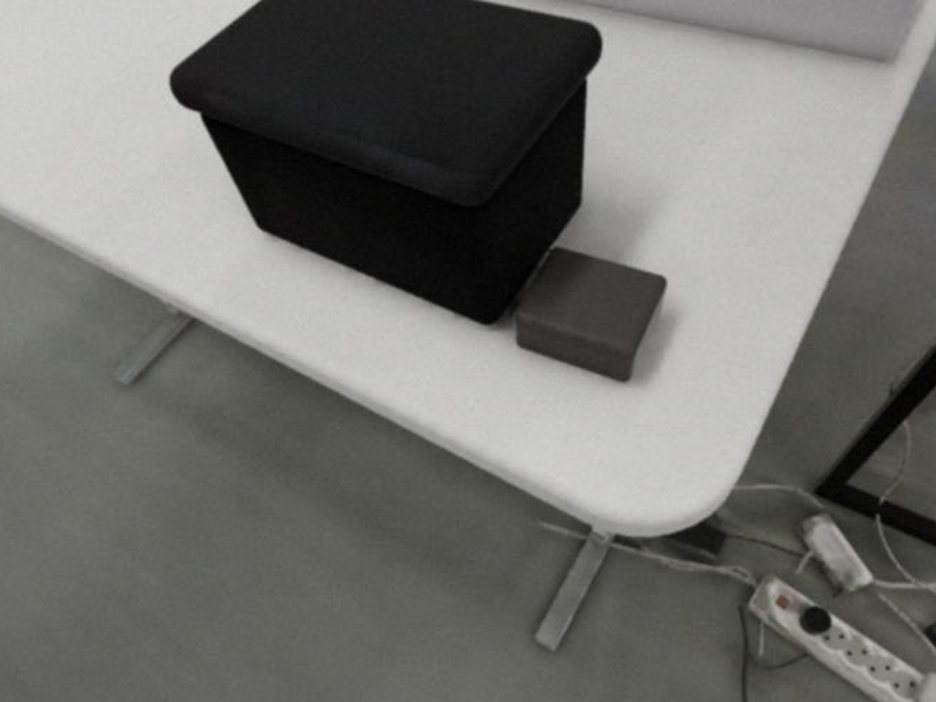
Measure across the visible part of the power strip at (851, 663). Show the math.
Actual size ~ 6.4 cm
Opposite edges: (842, 678), (869, 638)
Apparent size = sqrt((869 - 842)**2 + (678 - 638)**2) = 48 px
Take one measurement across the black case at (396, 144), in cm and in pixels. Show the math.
Actual size ~ 20.5 cm
Opposite edges: (177, 100), (582, 182)
Apparent size = sqrt((582 - 177)**2 + (182 - 100)**2) = 413 px
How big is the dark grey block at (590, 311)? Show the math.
Actual size ~ 6.1 cm
Opposite edges: (527, 290), (651, 332)
Apparent size = sqrt((651 - 527)**2 + (332 - 290)**2) = 131 px
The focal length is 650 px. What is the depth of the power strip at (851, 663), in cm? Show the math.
Depth = focal length * actual size / apparent size = 650 * 6.4 / 48 = 86.7 cm
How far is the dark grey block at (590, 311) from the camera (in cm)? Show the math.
Depth = focal length * actual size / apparent size = 650 * 6.1 / 131 = 30.3 cm
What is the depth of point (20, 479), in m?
1.227
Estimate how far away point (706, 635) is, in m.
0.930
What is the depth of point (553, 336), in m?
0.304
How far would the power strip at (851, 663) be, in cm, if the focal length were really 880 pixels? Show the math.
Depth = focal length * actual size / apparent size = 880 * 6.4 / 48 = 117.3 cm
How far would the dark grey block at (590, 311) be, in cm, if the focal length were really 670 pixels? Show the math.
Depth = focal length * actual size / apparent size = 670 * 6.1 / 131 = 31.2 cm
